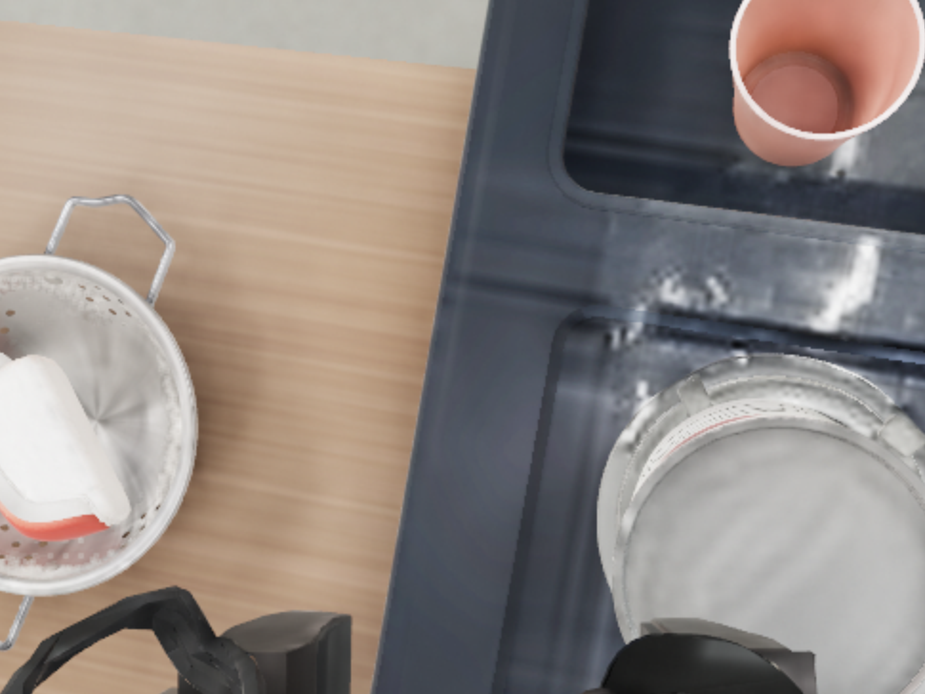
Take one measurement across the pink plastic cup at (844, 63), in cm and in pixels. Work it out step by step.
Actual span ≈ 4.7 cm
Edges: (730, 63), (923, 63)
Span in pixels = 923 - 730 = 193 px
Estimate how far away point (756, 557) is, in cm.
19.7
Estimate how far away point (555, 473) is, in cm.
26.2
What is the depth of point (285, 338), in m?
0.317
